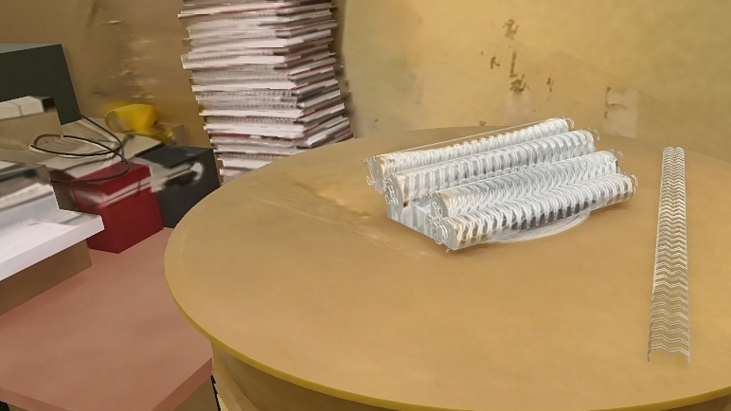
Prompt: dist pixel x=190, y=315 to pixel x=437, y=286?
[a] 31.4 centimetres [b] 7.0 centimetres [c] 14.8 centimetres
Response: c

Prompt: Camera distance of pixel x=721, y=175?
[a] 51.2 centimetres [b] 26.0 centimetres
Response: a

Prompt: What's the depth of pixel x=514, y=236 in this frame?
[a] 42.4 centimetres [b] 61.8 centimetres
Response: a

